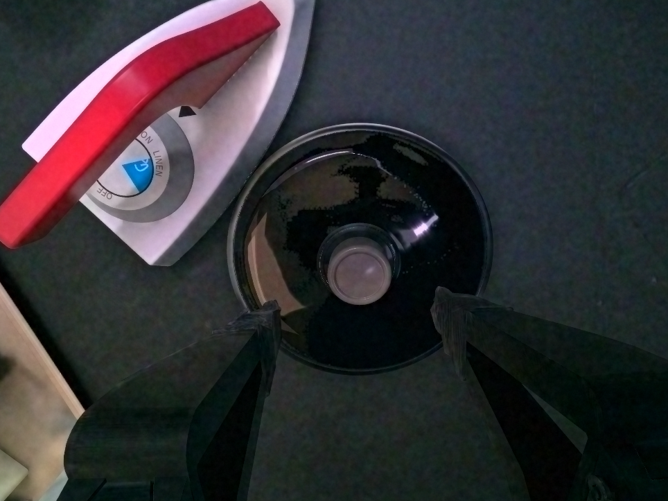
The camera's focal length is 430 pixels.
Which is farther from the spot the photo was taken from, the point at (x=520, y=330) or the point at (x=133, y=370)? the point at (x=133, y=370)
Judging by depth only, is the point at (x=355, y=340) nearer to the viewer than the point at (x=270, y=423)? yes
At what distance from the camera does the point at (x=160, y=391) appear? 0.078 m
Which is farther from the spot the photo was taken from, the point at (x=147, y=95) or the point at (x=424, y=423)? the point at (x=424, y=423)
How distant is the point at (x=355, y=340) from the point at (x=133, y=370)? 0.119 m
How much is the distance from the point at (x=147, y=95) to the point at (x=424, y=423)? 0.201 m
